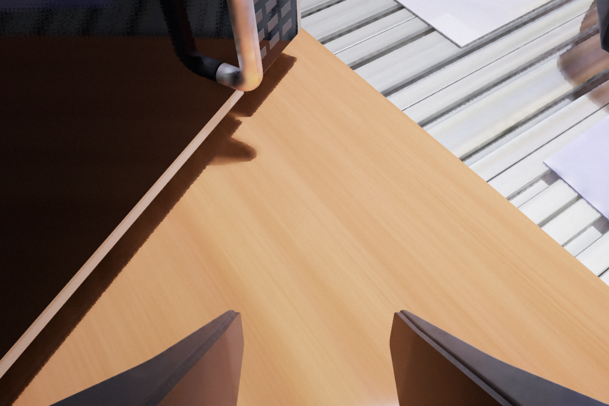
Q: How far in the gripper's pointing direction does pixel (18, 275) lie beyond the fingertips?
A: Something like 87 millimetres.
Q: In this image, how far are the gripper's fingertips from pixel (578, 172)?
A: I estimate 311 millimetres.
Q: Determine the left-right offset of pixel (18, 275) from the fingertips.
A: 137 millimetres to the left, more or less.
